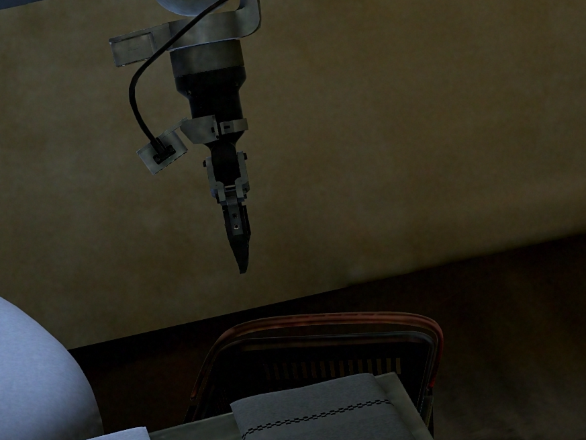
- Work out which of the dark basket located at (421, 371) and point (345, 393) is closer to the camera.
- Point (345, 393)
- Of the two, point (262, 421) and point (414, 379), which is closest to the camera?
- Point (262, 421)
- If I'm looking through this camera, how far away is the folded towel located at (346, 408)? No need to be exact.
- About 2.1 m
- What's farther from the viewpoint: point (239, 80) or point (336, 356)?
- Point (336, 356)
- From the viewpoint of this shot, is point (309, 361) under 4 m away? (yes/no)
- Yes
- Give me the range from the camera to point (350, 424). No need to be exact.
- About 2.1 m
